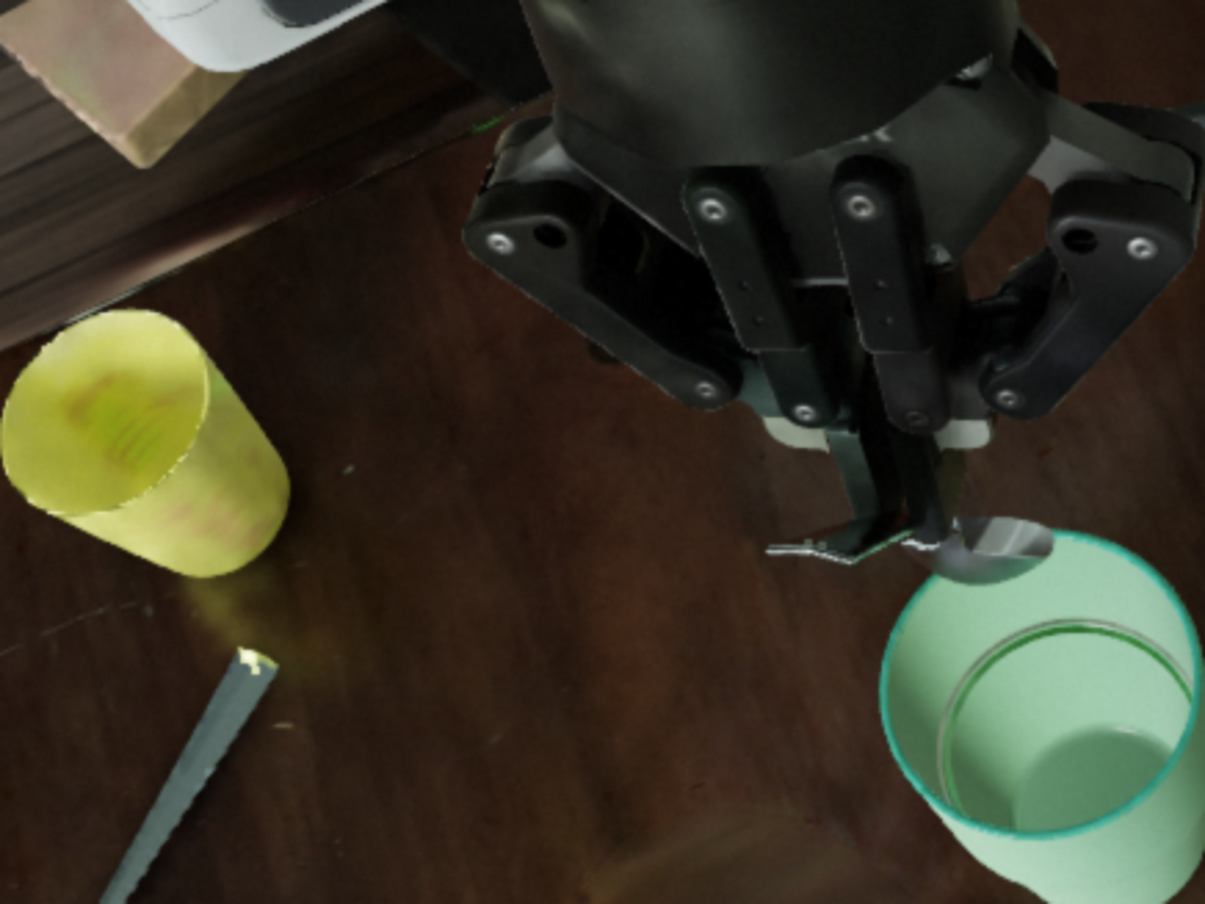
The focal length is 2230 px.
Operator: Who's closer to the camera, the green cup at 1115,789 or the yellow cup at 158,438?
Robot: The green cup
Operator: What does the yellow cup at 158,438 measure across?
Robot: About 10.0 centimeters
Operator: What's the camera's distance to the spoon?
Robot: About 48.6 centimeters
